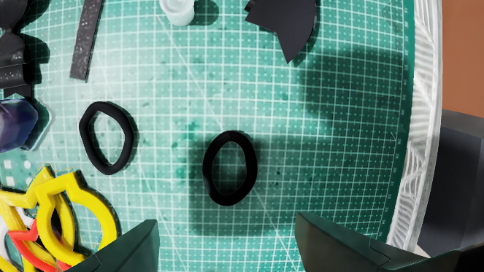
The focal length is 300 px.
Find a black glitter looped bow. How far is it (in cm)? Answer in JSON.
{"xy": [4, 55], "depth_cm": 14.9}
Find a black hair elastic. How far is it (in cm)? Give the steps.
Position in the image: (252, 160)
Opposite edges: (229, 130), (229, 206)
Span in pixels = 206 − 130 = 76 px
Real span ≈ 4.7 cm
Depth = focal length × real span / span in pixels = 300 × 4.7 / 76 = 18.6 cm
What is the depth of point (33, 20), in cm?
16.1
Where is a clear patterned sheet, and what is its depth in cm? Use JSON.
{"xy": [423, 7], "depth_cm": 14.9}
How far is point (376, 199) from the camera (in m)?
0.189
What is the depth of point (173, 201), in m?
0.194
